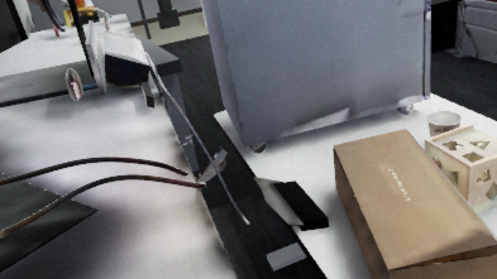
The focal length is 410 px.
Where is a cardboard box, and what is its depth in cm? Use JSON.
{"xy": [448, 239], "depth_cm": 70.4}
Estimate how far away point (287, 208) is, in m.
1.01
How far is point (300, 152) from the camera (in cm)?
130.0
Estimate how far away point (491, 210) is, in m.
0.94
